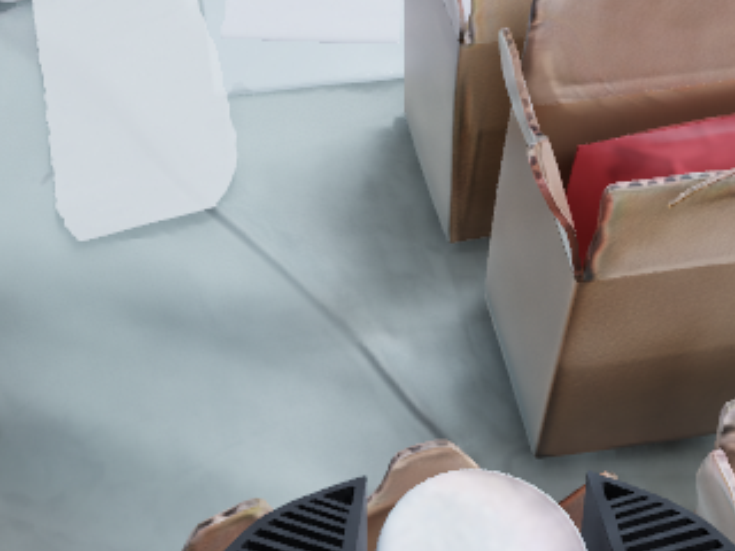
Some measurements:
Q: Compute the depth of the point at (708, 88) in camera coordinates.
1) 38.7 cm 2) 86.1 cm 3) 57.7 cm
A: 3)
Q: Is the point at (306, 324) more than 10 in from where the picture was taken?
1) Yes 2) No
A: 1)
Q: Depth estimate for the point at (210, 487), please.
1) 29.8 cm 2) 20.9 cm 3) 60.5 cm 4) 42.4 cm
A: 3)
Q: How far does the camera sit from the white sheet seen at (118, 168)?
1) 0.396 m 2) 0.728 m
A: 2)
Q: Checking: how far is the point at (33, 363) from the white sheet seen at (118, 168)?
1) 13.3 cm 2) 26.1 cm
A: 1)
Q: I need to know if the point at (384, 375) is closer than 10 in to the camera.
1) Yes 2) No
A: 2)
